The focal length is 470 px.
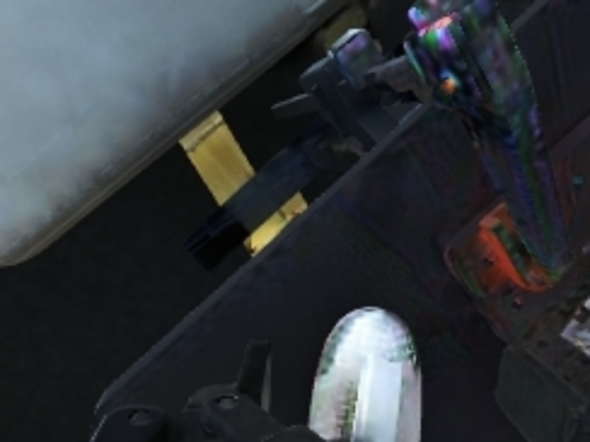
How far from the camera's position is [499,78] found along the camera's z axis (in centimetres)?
13.6

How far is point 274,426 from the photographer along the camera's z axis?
0.10 metres

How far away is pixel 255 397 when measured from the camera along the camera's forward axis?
0.11 m

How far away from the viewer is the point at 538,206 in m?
0.16

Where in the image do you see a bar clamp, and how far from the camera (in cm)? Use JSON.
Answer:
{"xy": [501, 126], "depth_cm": 14.3}

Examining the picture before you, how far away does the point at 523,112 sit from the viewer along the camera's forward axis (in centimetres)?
14.1

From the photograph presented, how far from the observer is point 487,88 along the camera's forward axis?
13.8 centimetres

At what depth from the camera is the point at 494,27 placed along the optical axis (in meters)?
0.13

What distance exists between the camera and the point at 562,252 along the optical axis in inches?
6.68
